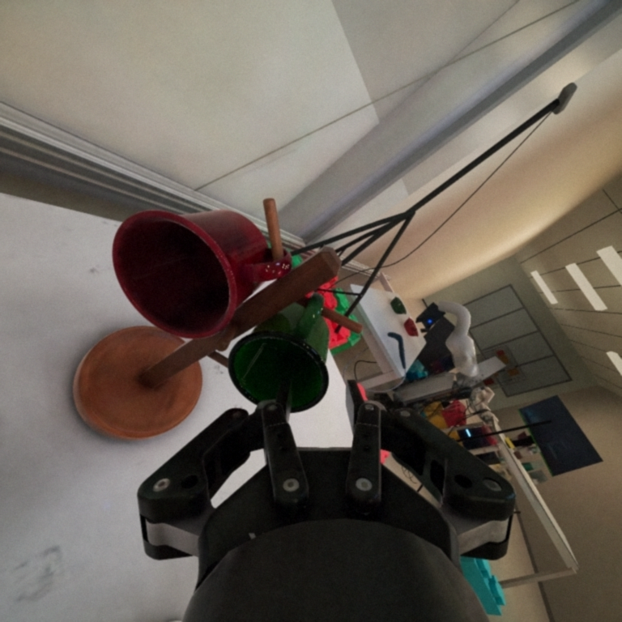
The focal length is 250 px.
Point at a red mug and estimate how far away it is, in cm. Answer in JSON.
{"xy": [204, 270], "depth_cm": 27.6}
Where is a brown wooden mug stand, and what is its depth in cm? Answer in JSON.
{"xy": [121, 368], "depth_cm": 30.5}
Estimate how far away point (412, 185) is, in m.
1.186
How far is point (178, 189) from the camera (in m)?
0.636
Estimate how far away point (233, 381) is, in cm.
22.9
